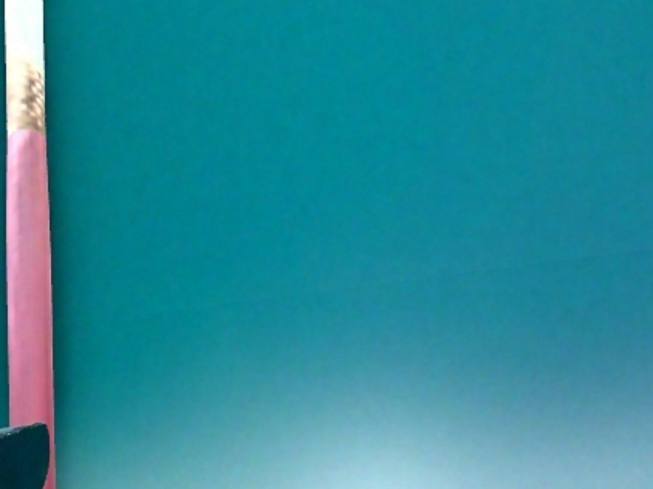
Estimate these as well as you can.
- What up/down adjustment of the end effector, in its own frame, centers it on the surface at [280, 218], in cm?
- In gripper coordinates, the vertical correction needed to align with the surface at [280, 218] is 1.9 cm up.
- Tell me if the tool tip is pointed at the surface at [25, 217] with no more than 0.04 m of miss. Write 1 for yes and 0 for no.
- 0
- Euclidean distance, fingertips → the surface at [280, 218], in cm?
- The surface at [280, 218] sits 10.5 cm from the gripper's fingertips.
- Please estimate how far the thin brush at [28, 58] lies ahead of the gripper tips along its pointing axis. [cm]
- To be level with the thin brush at [28, 58], the gripper must still advance 12.2 cm.
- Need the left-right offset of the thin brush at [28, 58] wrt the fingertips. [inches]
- Lining my fingers up with the thin brush at [28, 58] takes a sideways move of 2.9 in left.
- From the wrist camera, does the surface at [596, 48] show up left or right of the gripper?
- With respect to the fingers, the surface at [596, 48] is located on the right.
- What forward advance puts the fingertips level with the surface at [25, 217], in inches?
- The forward offset of the surface at [25, 217] from the gripper's fingertips along the gripper's axis is 3.6 in.
